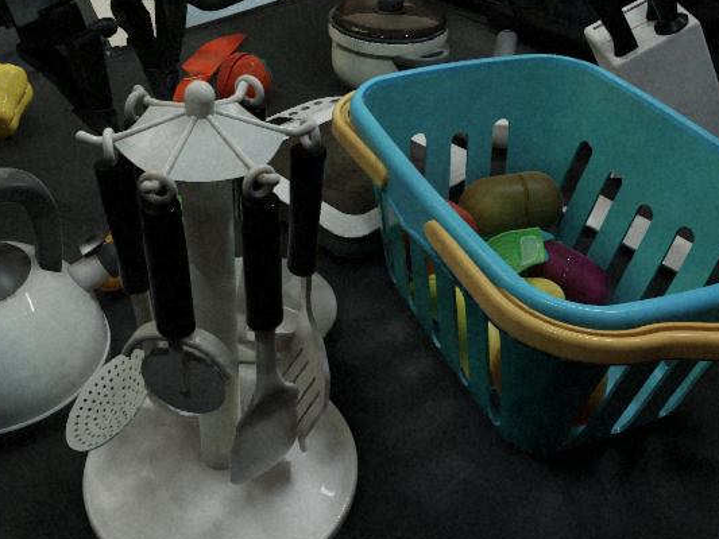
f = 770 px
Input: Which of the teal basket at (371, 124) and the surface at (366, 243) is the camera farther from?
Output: It would be the surface at (366, 243).
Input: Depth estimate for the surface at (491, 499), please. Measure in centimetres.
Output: The camera is 39.3 cm from the surface at (491, 499).
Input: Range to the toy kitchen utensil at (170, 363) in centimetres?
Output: It's 30.4 cm away.
